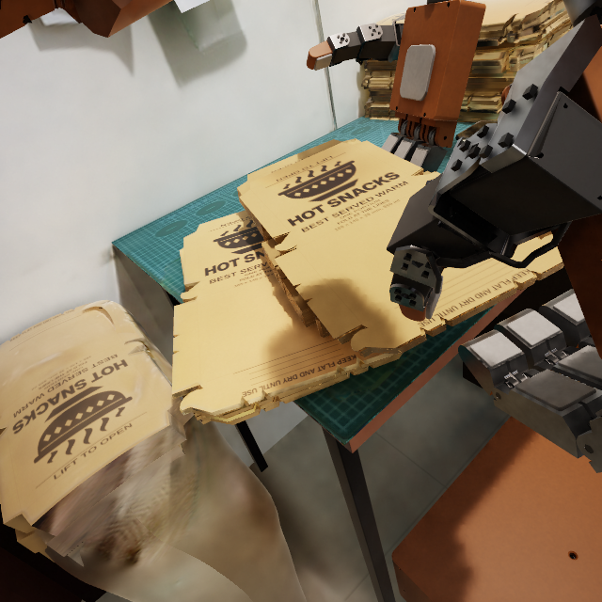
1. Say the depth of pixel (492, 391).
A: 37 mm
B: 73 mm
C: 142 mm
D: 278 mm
D
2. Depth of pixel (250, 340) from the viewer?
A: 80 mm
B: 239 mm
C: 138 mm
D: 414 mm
D
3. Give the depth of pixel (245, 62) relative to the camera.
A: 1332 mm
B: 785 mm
B
